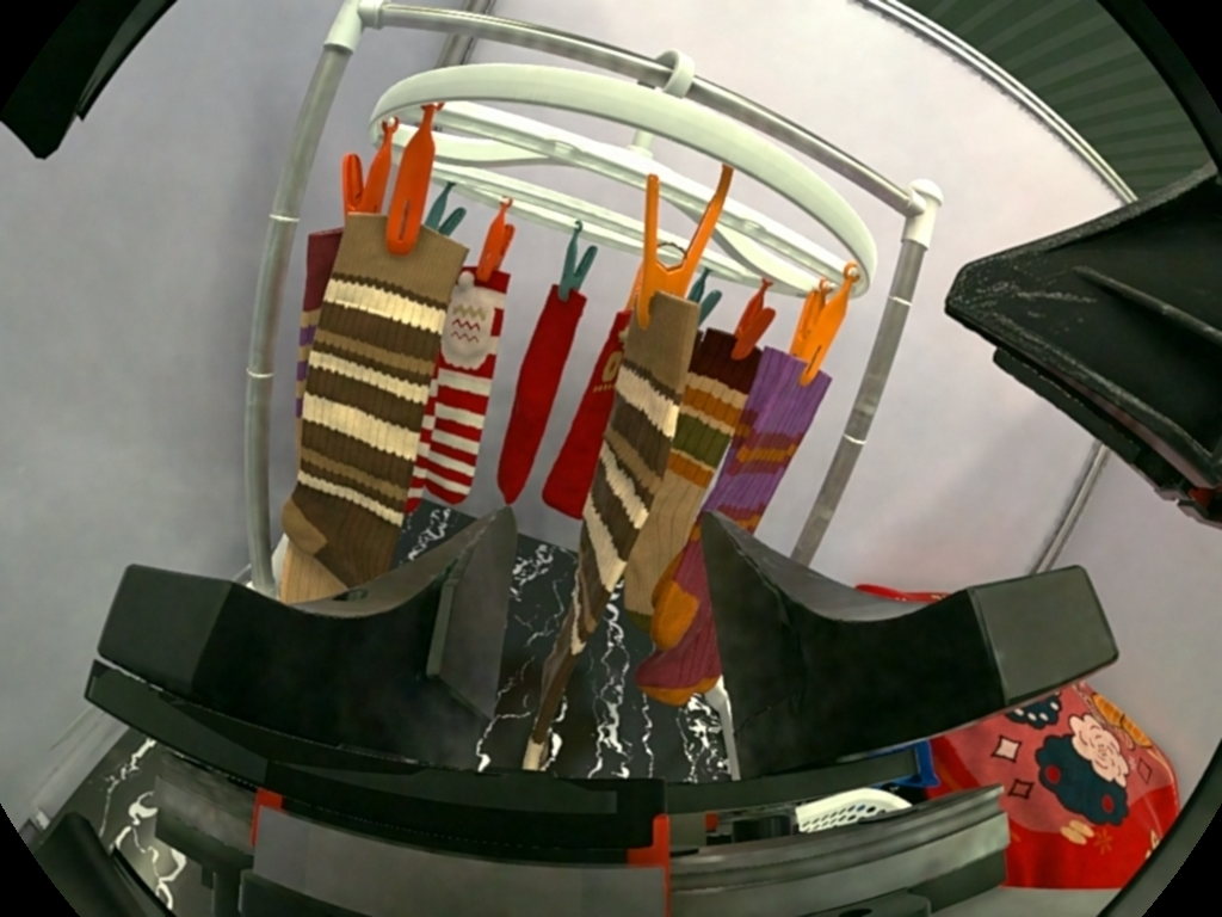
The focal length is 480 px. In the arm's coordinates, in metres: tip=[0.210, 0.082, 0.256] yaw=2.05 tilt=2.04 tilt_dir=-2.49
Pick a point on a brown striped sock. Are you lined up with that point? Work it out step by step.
Brown striped sock: pixel (602, 539)
Going straight down, the gripper lands at: (477, 869)
Gap right in the image ≈ 0.007 m
Gap up in the image ≈ 0.049 m
Image right, in the arm's axes = (cos(yaw), sin(yaw)) = (cos(2.05), sin(2.05)) = (-0.461, 0.887)
Image up, in the arm's axes = (-sin(yaw), cos(yaw)) = (-0.887, -0.461)
Move = gap right * image right + gap up * image up = 0.007 * (-0.461, 0.887) + 0.049 * (-0.887, -0.461) = (-0.047, -0.016) m
New position = tip + move = (0.210, 0.082) + (-0.047, -0.016) = (0.163, 0.066) m
Length of the move = sqrt((-0.047)^2 + (-0.016)^2) = 0.050 m
Lined up (within 0.02 m)? 0.050 >= 0.02, so no
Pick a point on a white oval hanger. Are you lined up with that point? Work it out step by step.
White oval hanger: pixel (610, 98)
Going straight down, the gripper lands at: (477, 869)
Gap right in the image ≈ -0.040 m, ignoring height (the point only appears right of the landing spot because of the viewpoint)
Gap up in the image ≈ 0.039 m
Image right, in the arm's axes = (cos(yaw), sin(yaw)) = (cos(2.05), sin(2.05)) = (-0.461, 0.887)
Image up, in the arm's axes = (-sin(yaw), cos(yaw)) = (-0.887, -0.461)
Move = gap right * image right + gap up * image up = -0.040 * (-0.461, 0.887) + 0.039 * (-0.887, -0.461) = (-0.016, -0.053) m
New position = tip + move = (0.210, 0.082) + (-0.016, -0.053) = (0.194, 0.029) m
Length of the move = sqrt((-0.016)^2 + (-0.053)^2) = 0.055 m
Lined up (within 0.02 m)? 0.055 >= 0.02, so no
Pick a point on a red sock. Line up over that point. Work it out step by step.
Red sock: pixel (523, 429)
Going straight down, the gripper lands at: (477, 869)
Gap right in the image ≈ -0.067 m, ignoring height (the point only appears right of the landing spot because of the viewpoint)
Gap up in the image ≈ 0.359 m
Image right, in the arm's axes = (cos(yaw), sin(yaw)) = (cos(2.05), sin(2.05)) = (-0.461, 0.887)
Image up, in the arm's axes = (-sin(yaw), cos(yaw)) = (-0.887, -0.461)
Move = gap right * image right + gap up * image up = -0.067 * (-0.461, 0.887) + 0.359 * (-0.887, -0.461) = (-0.288, -0.225) m
New position = tip + move = (0.210, 0.082) + (-0.288, -0.225) = (-0.078, -0.143) m
Length of the move = sqrt((-0.288)^2 + (-0.225)^2) = 0.365 m
Lined up already (within 0.02 m)? 0.365 >= 0.02, so no
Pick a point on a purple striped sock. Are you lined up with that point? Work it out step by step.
Purple striped sock: pixel (684, 603)
Going straight down, the gripper lands at: (477, 869)
Gap right in the image ≈ 0.084 m
Gap up in the image ≈ 0.123 m
Image right, in the arm's axes = (cos(yaw), sin(yaw)) = (cos(2.05), sin(2.05)) = (-0.461, 0.887)
Image up, in the arm's axes = (-sin(yaw), cos(yaw)) = (-0.887, -0.461)
Move = gap right * image right + gap up * image up = 0.084 * (-0.461, 0.887) + 0.123 * (-0.887, -0.461) = (-0.148, 0.018) m
New position = tip + move = (0.210, 0.082) + (-0.148, 0.018) = (0.062, 0.100) m
Length of the move = sqrt((-0.148)^2 + 0.018^2) = 0.149 m
Lined up (within 0.02 m)? 0.149 >= 0.02, so no
